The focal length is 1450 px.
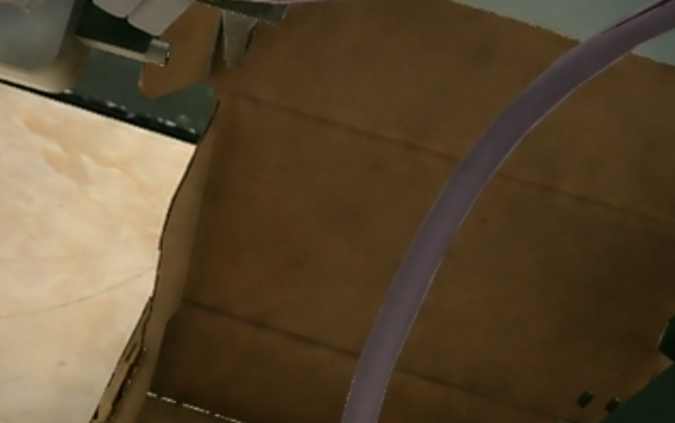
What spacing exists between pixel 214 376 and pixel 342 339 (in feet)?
0.180

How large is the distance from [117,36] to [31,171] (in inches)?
14.82

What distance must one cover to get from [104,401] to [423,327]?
0.373 ft

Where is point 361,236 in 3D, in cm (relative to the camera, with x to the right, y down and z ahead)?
(0.8, 0.8, 49.2)

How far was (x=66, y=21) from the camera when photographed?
0.891 feet

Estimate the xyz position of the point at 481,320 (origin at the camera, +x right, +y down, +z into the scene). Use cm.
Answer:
(4.9, 3.7, 50.2)

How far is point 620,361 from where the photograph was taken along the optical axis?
49.9cm

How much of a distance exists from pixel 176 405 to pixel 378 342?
28.1 centimetres

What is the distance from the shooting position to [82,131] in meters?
0.668

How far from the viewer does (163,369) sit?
0.544 m

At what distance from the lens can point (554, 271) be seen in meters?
0.484

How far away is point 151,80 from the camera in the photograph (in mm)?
439

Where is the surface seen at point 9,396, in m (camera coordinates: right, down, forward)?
(-0.123, 0.069, 0.538)

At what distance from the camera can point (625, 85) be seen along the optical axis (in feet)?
1.464

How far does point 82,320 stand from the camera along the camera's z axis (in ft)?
1.890

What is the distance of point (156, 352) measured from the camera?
526mm

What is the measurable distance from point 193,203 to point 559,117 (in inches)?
4.76
